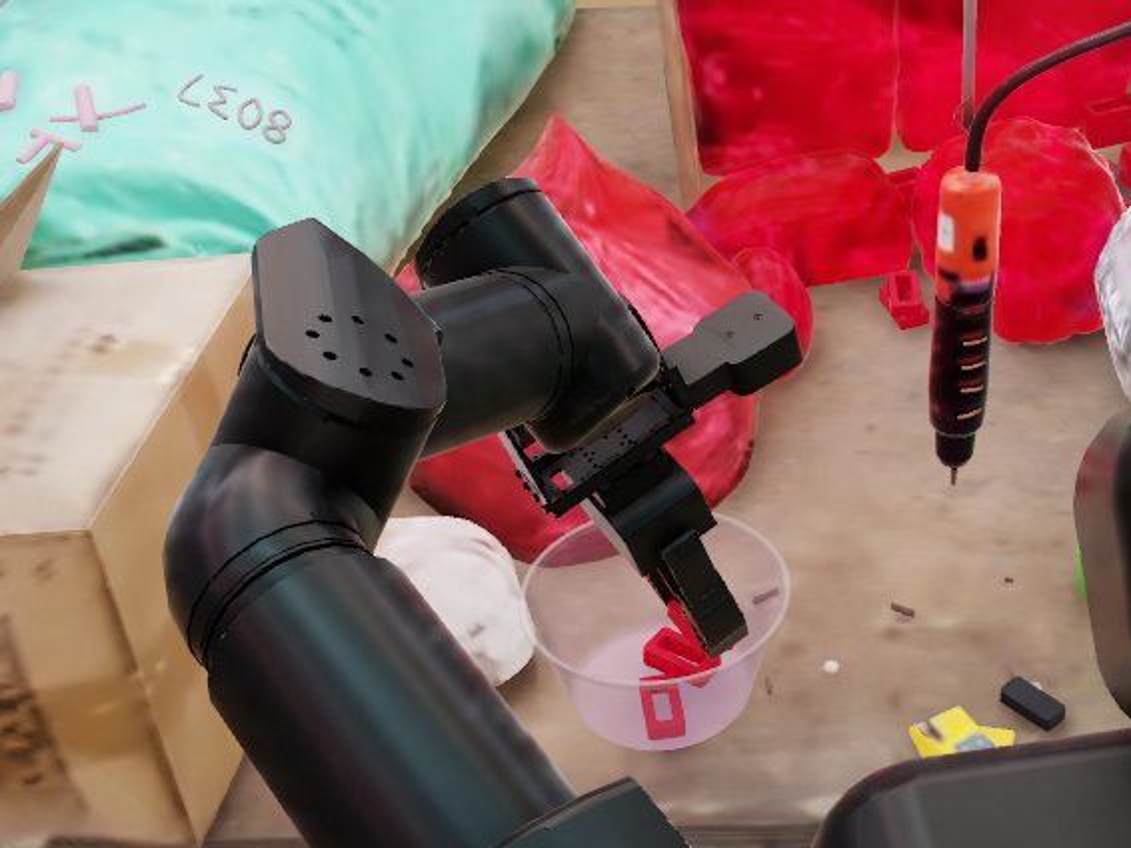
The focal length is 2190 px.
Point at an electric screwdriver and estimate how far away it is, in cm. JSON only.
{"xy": [950, 385], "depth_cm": 134.4}
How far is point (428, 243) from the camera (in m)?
1.09
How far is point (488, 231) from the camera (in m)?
1.08
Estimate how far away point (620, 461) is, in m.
1.22
